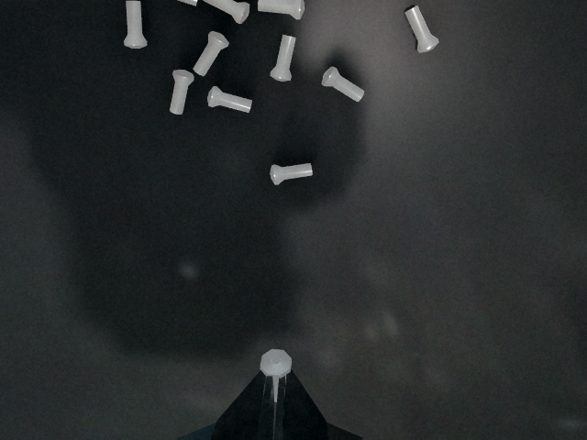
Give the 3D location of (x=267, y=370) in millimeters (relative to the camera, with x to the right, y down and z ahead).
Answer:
(-5, 28, 113)

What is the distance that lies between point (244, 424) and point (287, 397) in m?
0.014

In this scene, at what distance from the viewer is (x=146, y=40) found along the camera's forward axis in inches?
6.62

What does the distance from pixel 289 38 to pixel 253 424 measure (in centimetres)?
11.1

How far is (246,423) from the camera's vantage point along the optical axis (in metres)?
0.090

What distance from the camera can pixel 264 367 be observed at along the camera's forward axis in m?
0.113

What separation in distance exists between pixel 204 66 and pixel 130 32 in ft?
0.071

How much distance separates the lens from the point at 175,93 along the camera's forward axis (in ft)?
0.564

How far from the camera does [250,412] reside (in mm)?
94

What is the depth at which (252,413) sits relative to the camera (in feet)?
0.308

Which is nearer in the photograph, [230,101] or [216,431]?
[216,431]

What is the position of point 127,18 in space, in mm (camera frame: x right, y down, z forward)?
(-45, -54, 165)

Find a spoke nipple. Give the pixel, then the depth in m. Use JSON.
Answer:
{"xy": [135, 10], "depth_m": 0.164}

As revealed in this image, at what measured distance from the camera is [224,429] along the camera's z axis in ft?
0.288

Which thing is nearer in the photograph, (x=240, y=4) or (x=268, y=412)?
(x=268, y=412)

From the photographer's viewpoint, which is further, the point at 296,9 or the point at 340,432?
the point at 296,9

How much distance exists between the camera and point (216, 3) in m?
0.163

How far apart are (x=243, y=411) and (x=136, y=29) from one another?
113 mm
